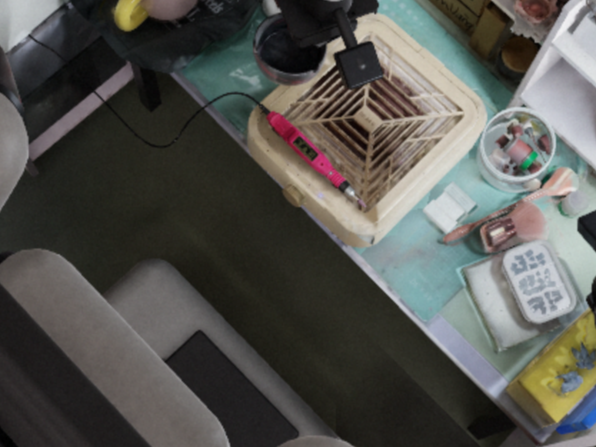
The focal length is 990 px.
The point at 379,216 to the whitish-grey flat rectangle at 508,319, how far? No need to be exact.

20 cm

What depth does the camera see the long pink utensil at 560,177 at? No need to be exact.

123 cm

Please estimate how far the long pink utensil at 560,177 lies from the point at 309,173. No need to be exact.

32 cm

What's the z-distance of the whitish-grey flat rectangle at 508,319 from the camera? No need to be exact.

119 cm

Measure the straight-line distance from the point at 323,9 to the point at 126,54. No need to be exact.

33 cm

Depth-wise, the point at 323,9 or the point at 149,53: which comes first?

the point at 323,9

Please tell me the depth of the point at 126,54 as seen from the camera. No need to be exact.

127 cm

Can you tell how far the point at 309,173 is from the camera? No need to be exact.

116 cm

